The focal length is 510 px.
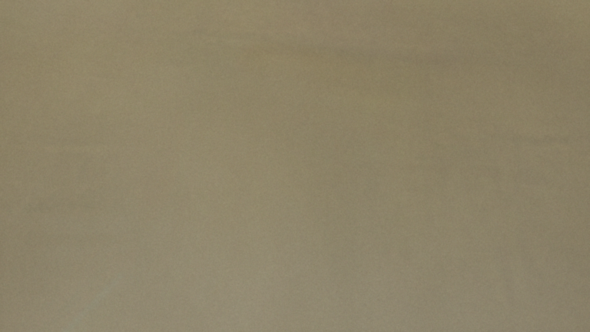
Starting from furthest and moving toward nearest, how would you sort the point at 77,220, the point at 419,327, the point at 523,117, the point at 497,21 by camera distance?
the point at 497,21
the point at 523,117
the point at 77,220
the point at 419,327

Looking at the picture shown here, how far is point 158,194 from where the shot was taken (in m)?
0.214

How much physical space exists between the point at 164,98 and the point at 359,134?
3.65 inches

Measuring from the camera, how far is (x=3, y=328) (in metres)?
0.185

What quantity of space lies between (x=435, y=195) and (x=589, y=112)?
86 mm

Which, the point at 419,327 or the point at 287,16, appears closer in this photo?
the point at 419,327

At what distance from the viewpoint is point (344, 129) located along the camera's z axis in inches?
9.02

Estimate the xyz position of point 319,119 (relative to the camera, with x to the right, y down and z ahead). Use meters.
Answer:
(0.011, -0.021, 0.232)

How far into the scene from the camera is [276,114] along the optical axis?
235 millimetres

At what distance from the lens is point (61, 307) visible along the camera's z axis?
0.621 ft

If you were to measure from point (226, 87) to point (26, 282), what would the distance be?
0.118 m

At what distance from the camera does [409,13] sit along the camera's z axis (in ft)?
0.882

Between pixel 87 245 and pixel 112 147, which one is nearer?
pixel 87 245

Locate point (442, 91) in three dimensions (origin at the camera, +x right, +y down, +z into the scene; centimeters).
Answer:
(6.9, -3.5, 24.0)

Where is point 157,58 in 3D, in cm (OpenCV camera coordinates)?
(-6.9, -5.4, 25.5)

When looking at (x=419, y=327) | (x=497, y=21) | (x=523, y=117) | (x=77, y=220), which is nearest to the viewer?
(x=419, y=327)

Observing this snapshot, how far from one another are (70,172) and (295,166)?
97mm

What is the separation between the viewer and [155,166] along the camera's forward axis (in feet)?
0.725

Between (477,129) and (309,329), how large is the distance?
11.5cm

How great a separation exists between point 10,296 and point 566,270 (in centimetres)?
20.9

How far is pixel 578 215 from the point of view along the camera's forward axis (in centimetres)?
20.4

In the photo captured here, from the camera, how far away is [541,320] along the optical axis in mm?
183

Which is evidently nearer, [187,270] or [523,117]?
[187,270]
